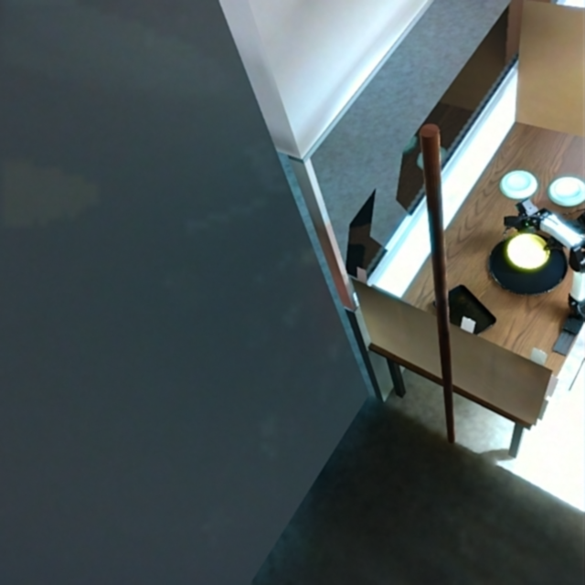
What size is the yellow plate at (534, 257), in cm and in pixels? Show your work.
Actual span ≈ 18.4 cm
Edges: (514, 237), (541, 264)
Span in pixels = sqrt((541 - 514)^2 + (264 - 237)^2) = 38 px
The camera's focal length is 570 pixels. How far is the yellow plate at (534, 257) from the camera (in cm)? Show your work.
Distance from the camera = focal length * actual span / span in pixels = 570 * 18.4 / 38 = 276.0 cm
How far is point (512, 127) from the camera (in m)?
3.277
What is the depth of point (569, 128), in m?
3.116
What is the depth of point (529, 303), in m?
2.697
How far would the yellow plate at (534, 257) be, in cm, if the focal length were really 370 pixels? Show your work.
Distance from the camera = focal length * actual span / span in pixels = 370 * 18.4 / 38 = 179.2 cm
